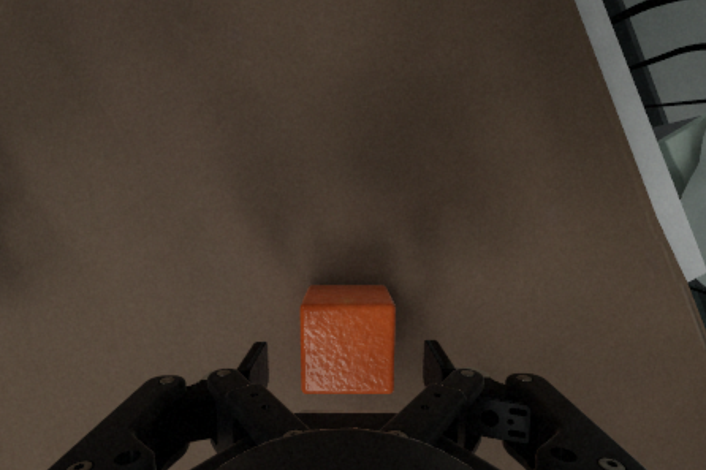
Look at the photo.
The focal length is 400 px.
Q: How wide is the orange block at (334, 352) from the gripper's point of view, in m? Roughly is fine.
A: 0.05
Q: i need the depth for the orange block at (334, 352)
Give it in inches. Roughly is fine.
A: 8
